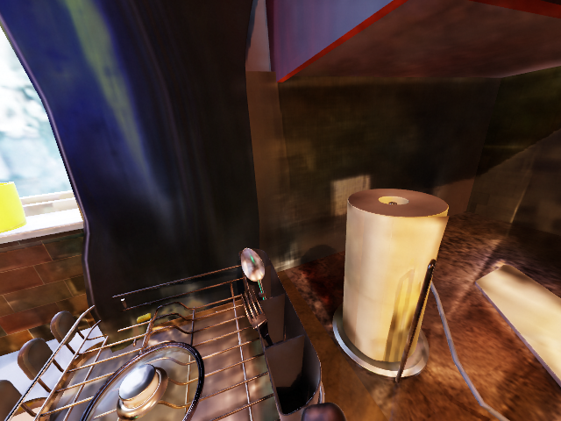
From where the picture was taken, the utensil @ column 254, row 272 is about 0.382 m away.
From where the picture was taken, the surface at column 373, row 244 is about 0.290 m away.
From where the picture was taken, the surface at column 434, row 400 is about 0.313 m away.
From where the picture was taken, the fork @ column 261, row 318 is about 0.283 m away.
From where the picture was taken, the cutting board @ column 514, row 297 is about 0.464 m away.
